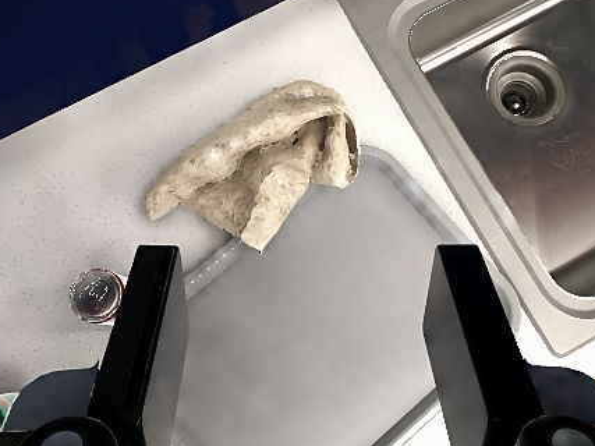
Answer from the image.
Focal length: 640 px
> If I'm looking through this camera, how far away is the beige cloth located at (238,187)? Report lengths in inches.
30.1
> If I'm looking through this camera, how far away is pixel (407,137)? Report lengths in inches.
31.6
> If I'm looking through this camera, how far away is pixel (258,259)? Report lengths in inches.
30.2
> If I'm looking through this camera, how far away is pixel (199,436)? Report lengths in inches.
28.7
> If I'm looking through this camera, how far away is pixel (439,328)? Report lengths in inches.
4.3
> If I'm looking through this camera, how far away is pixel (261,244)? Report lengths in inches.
28.6
